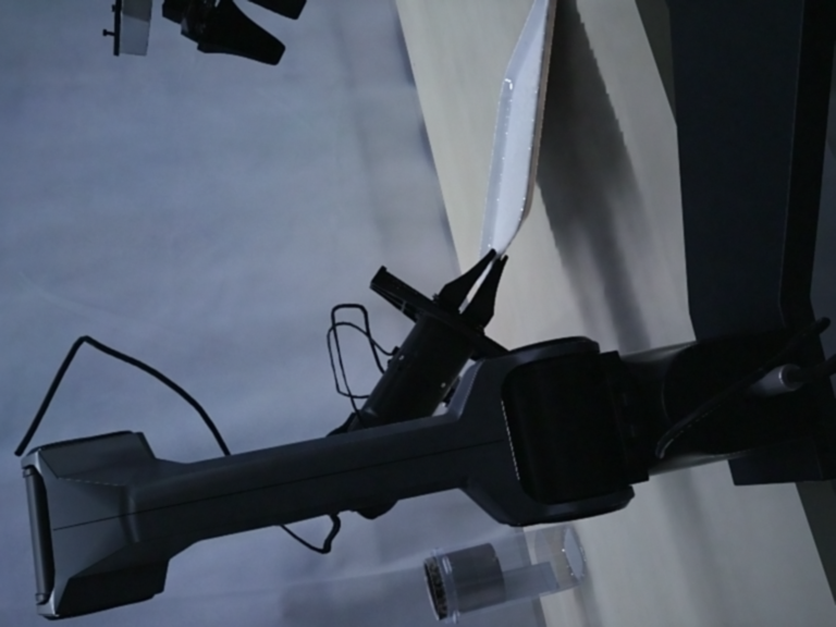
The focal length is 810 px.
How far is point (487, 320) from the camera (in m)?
0.701
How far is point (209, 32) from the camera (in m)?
0.744
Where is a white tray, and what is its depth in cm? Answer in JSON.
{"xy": [531, 80], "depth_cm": 78.2}
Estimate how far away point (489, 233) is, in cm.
84.6
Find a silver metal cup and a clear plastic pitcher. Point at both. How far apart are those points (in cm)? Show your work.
Silver metal cup: pixel (437, 595), depth ≈ 89.7 cm
Clear plastic pitcher: pixel (541, 570), depth ≈ 91.6 cm
Offset in the image plane ≈ 12.1 cm
Depth offset = 91.6 − 89.7 = 1.9 cm
Straight-line distance = √(offset in the image plane² + depth offset²) = √(12.1² + 1.9²) = 12.2 cm
